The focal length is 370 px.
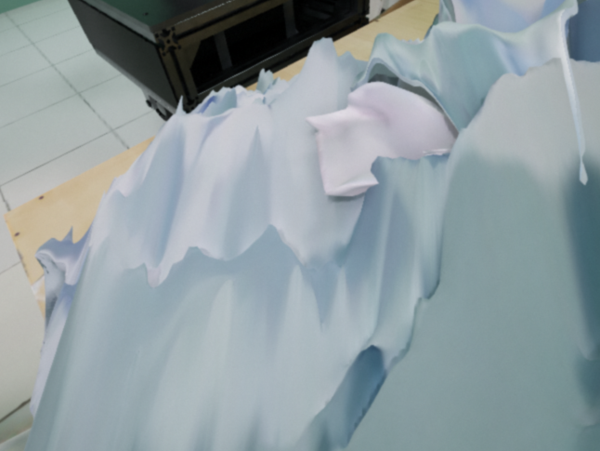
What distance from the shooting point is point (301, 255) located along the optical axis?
17.2 cm

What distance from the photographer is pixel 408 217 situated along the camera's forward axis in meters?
0.143

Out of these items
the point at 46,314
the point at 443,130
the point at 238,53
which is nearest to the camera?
the point at 443,130

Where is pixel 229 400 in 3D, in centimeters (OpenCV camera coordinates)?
(-2.6, 6.4, 13.4)

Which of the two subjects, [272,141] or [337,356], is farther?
[272,141]

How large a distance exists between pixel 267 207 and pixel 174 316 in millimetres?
67

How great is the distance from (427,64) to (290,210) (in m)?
0.094

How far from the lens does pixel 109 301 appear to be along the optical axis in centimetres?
14.4

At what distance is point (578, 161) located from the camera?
127mm

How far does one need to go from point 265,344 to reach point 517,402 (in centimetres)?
8.1

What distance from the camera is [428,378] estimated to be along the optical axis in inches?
4.43

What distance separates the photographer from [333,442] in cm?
12.3

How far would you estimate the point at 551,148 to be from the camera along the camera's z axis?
131 millimetres

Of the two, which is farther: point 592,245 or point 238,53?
point 238,53

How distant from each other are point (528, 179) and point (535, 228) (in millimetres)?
18

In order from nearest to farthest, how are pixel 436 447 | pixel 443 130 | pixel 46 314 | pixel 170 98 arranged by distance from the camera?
pixel 436 447 < pixel 443 130 < pixel 46 314 < pixel 170 98

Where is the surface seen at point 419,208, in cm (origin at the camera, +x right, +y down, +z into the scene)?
(4.5, -0.6, 14.1)

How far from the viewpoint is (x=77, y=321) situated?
0.464ft

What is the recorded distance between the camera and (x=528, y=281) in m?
0.117

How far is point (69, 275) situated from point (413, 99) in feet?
0.936

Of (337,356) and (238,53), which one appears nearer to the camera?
(337,356)

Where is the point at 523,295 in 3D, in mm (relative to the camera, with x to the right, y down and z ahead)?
(69, 21, 116)

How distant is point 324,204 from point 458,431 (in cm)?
10.4
